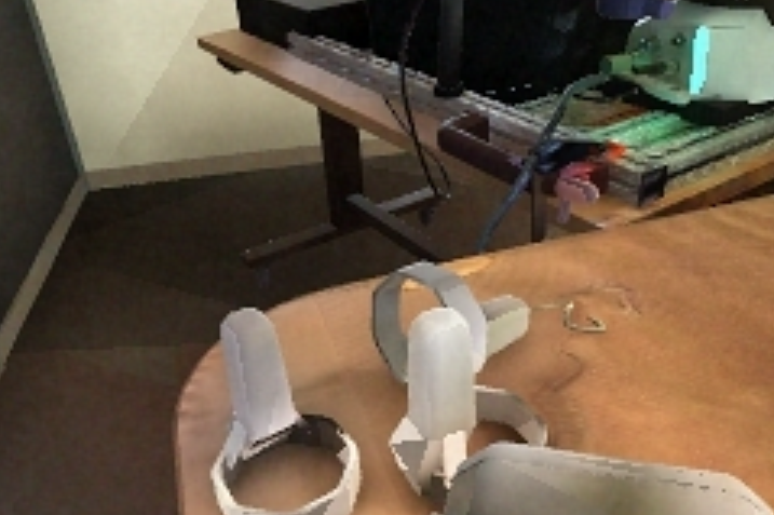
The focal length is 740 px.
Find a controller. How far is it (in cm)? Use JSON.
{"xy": [254, 331], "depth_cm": 43.0}
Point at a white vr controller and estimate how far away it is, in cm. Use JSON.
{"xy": [429, 468], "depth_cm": 45.3}
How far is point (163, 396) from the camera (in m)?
1.820
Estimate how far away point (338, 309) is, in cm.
66.7
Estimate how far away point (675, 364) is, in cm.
56.8
